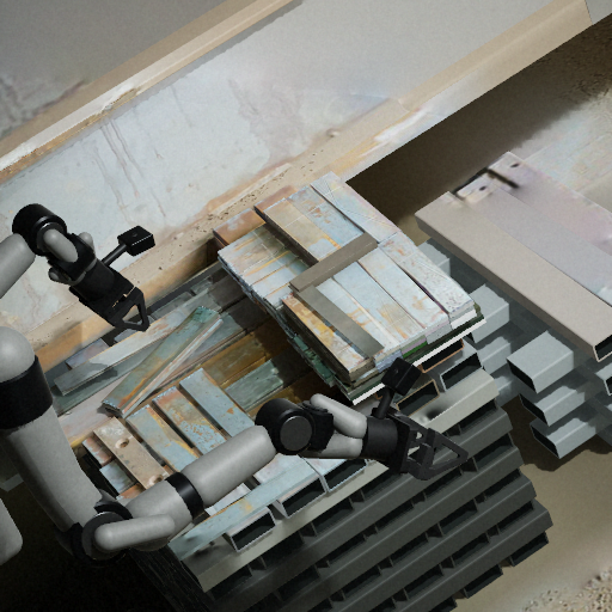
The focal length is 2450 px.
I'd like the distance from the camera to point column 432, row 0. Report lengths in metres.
Approx. 4.04 m
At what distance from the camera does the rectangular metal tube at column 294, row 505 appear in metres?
Approx. 3.56 m
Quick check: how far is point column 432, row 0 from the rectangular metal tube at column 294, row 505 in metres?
Approx. 0.95 m
